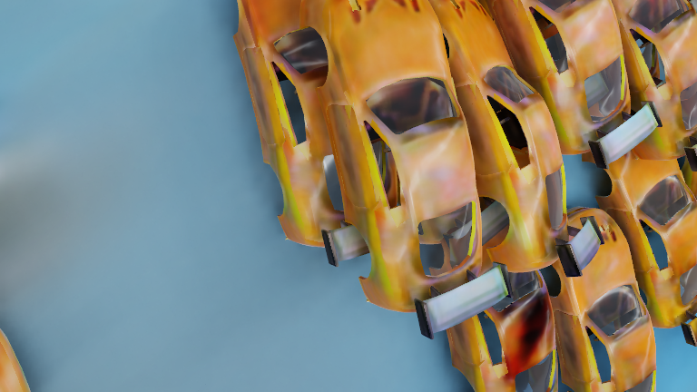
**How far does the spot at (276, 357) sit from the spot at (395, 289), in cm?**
About 7.1 centimeters.

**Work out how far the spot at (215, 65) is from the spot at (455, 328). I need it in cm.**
About 16.1 centimeters.

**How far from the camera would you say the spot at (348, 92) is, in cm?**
About 23.9 centimeters.

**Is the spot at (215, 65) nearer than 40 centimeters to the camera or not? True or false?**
True.

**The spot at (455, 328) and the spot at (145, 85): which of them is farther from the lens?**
The spot at (455, 328).

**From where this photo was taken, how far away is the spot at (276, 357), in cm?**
About 29.1 centimeters.

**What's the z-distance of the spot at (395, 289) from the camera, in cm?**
About 25.2 centimeters.

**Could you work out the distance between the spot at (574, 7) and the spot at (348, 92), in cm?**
About 12.4 centimeters.

